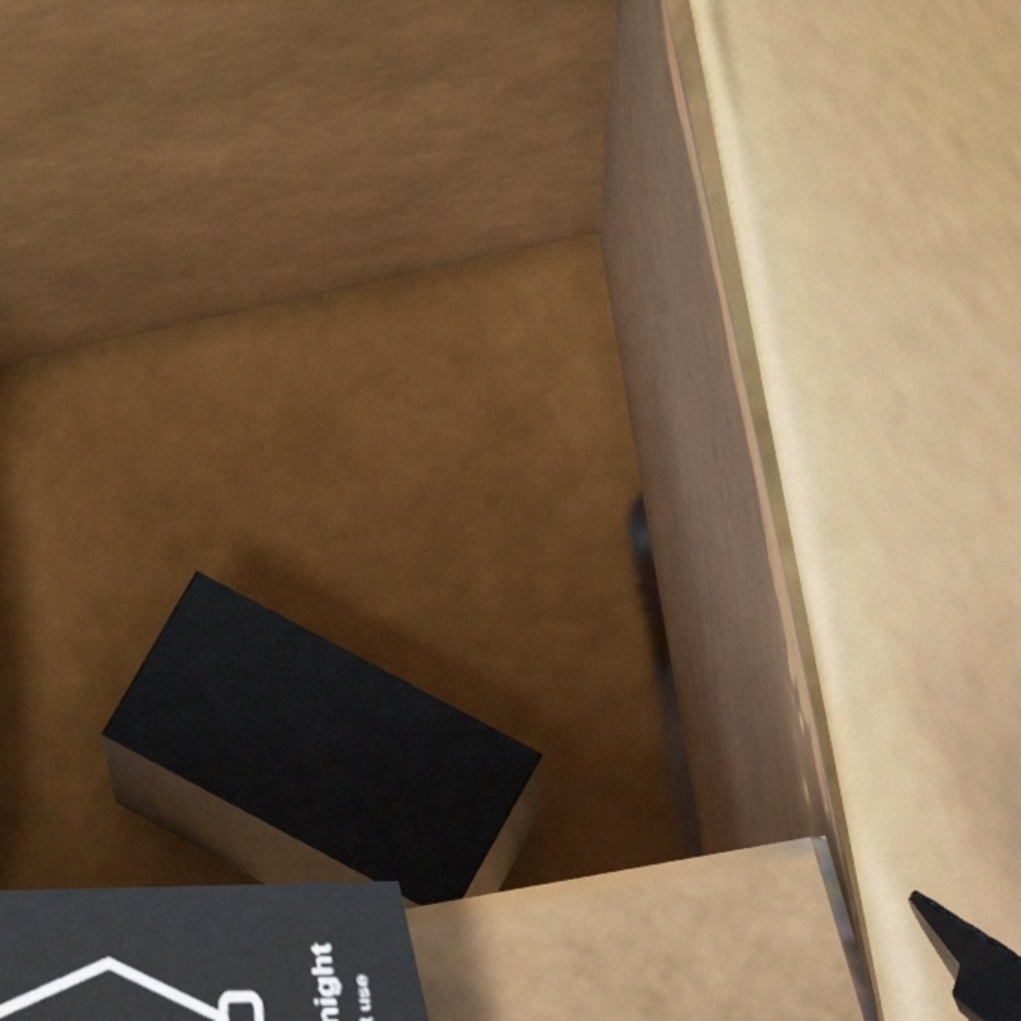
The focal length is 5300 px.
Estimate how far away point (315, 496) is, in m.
1.340
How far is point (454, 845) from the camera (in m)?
1.242
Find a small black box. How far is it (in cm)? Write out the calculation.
Position in the image: (418, 793)
Endpoints: (135, 676), (507, 873)
Apparent size = √((507 - 135)² + (873 - 676)²) = 421 px
Actual size ≈ 10.4 cm
Depth = focal length · actual size / apparent size = 5300 · 10.4 / 421 = 130.9 cm
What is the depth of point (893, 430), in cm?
105.4
